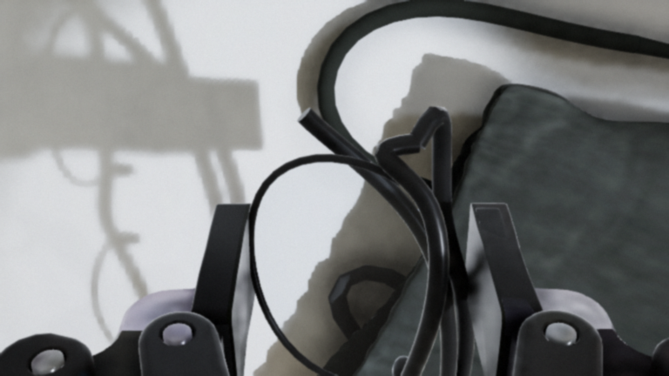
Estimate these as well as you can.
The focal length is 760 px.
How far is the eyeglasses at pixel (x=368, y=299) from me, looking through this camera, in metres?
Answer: Maybe 0.146 metres.
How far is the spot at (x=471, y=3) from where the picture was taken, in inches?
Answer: Depth: 7.6 inches.
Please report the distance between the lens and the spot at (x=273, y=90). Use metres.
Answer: 0.211 metres or so.
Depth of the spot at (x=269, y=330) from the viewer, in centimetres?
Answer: Estimated at 25.2 centimetres.
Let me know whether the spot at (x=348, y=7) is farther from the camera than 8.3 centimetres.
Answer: Yes.
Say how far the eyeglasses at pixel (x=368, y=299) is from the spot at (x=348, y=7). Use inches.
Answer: It's about 3.4 inches.
